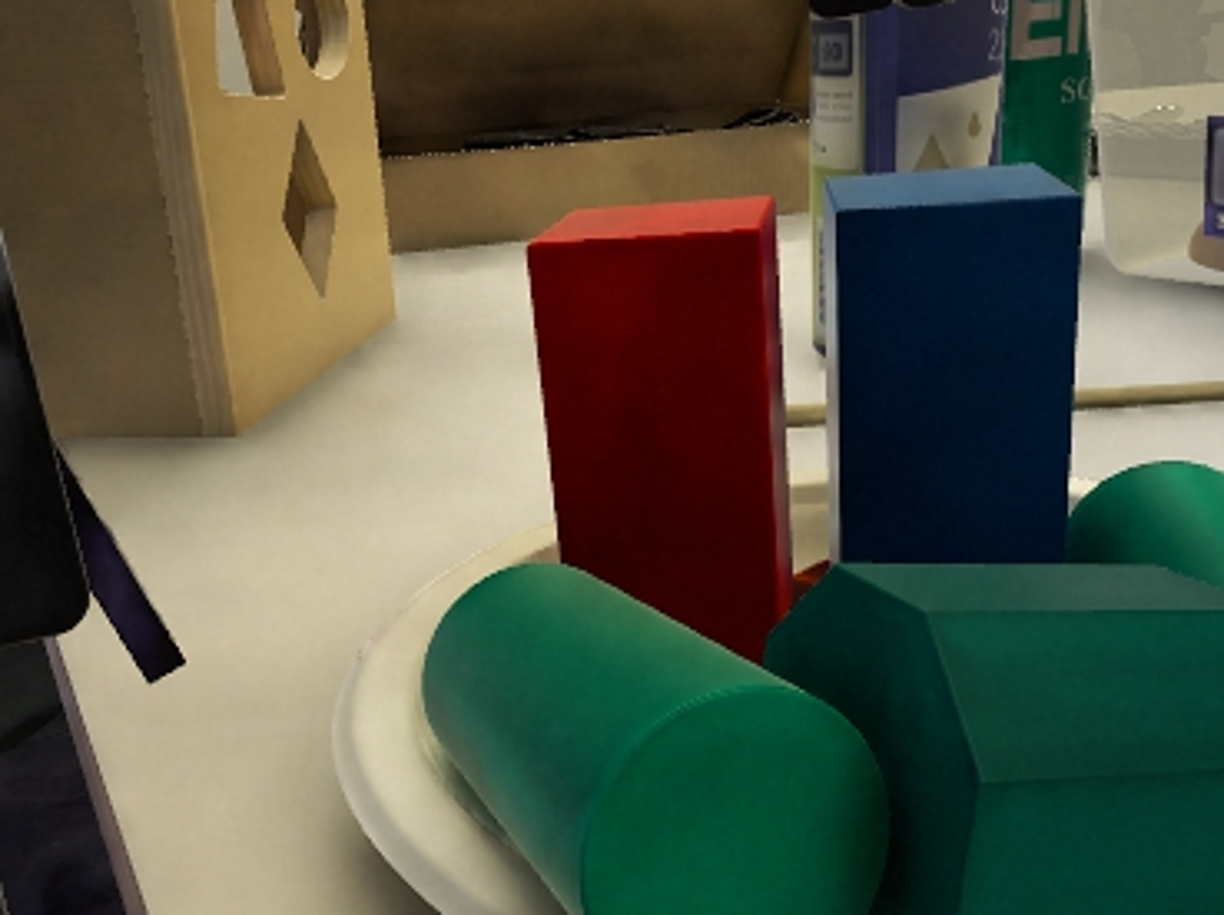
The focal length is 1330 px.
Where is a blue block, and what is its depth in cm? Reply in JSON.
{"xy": [963, 406], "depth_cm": 17.3}
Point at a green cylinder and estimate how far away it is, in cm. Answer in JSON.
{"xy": [548, 694], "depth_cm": 12.8}
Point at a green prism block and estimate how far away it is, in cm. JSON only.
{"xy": [1053, 833], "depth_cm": 11.1}
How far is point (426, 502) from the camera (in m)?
0.30
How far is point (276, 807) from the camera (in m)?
0.18
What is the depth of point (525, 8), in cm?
64.5
